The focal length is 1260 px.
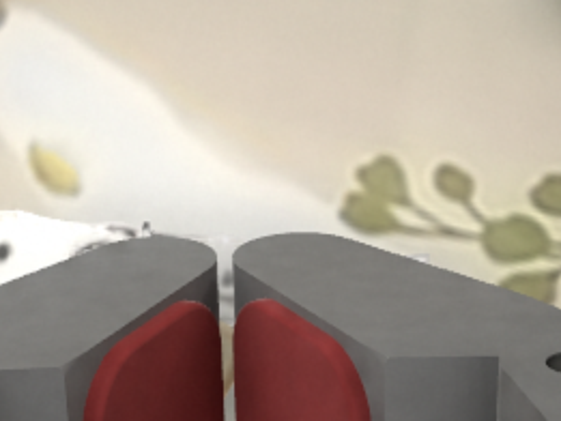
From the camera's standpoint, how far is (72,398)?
14.6 centimetres

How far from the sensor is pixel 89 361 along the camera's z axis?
14.8 cm

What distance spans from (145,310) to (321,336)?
0.075ft

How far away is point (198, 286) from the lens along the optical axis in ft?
0.559

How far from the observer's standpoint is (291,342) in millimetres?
158

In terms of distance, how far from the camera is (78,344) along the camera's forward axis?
14.9 cm

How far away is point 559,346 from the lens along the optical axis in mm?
143

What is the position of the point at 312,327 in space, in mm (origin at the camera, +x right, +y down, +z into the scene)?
(4, 15, 156)

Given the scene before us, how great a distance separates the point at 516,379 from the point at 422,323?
0.020m

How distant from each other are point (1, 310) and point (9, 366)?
17 millimetres

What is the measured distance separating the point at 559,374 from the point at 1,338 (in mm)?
66

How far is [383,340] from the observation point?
149 millimetres

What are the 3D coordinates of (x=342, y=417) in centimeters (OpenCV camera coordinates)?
(0.7, 2.5, 15.0)

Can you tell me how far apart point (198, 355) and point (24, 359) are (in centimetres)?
2.9

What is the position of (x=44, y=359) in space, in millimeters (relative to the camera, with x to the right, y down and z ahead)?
(-28, 17, 145)

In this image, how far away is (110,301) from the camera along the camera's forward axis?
6.36 inches

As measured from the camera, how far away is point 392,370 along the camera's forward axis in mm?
145
